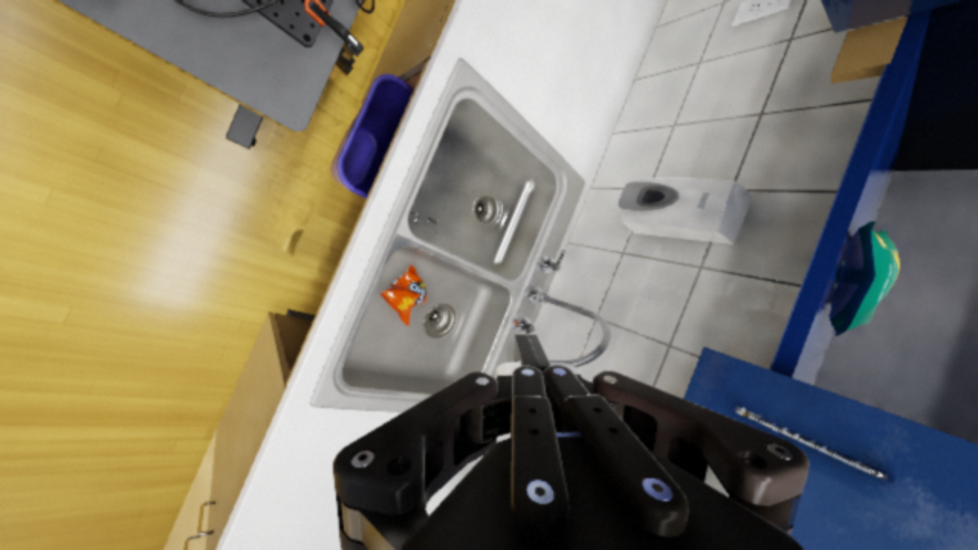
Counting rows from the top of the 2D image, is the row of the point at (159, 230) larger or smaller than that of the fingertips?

Smaller

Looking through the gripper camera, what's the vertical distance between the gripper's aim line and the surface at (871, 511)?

Down: 17.8 cm

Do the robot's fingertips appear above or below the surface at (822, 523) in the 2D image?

Above

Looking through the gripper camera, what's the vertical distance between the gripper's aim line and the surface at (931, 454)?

Down: 12.2 cm

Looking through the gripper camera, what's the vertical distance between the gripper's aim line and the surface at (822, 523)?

Down: 20.3 cm

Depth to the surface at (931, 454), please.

About 25.9 cm

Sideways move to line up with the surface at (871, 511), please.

Right: 30.9 cm

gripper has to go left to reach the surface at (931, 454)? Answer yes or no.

No

